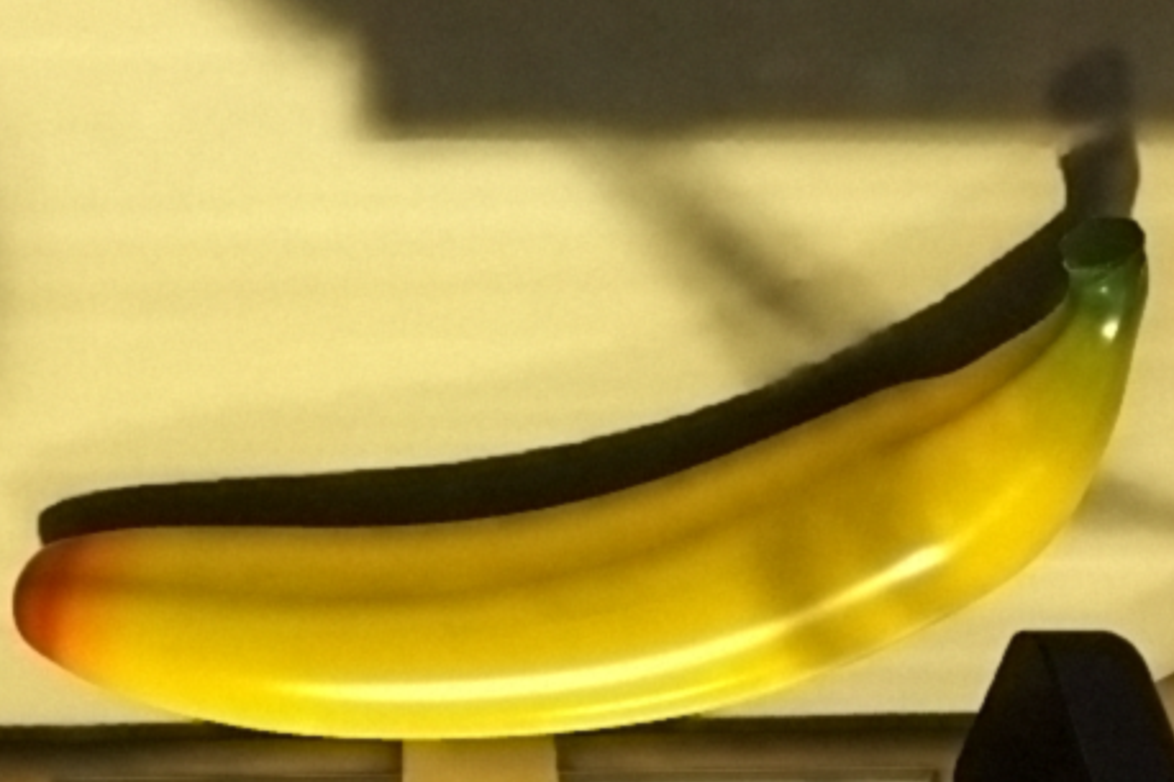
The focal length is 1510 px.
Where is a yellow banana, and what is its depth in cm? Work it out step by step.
Location: (1006, 437)
Opposite edges: (142, 702), (1122, 395)
Span in the image = sqrt((1122 - 142)^2 + (702 - 395)^2) = 1027 px
Real span ≈ 15.4 cm
Depth = focal length * real span / span in the image = 1510 * 15.4 / 1027 = 22.6 cm
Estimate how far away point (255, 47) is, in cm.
19.9
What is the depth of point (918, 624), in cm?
22.2
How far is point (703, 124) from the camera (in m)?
0.21
